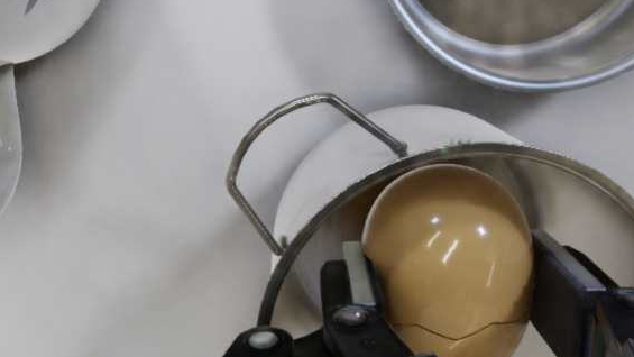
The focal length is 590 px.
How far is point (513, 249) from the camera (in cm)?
13.7
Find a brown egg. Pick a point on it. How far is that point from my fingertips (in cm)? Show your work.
Where the fingertips would meet: pixel (437, 264), depth ≈ 16.7 cm
Brown egg: pixel (438, 235), depth ≈ 13.5 cm
Forward = object depth - fingertip depth = 13.5 - 16.7 = -3.2 cm
Right of the fingertips ≈ -0.7 cm
Down from the fingertips ≈ -1.1 cm
Distance = sqrt(forward^2 + right^2 + down^2) = sqrt((-3.2)^2 + (-0.7)^2 + (-1.1)^2) = 3.5 cm
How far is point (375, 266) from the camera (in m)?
0.146
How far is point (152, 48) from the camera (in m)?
0.178
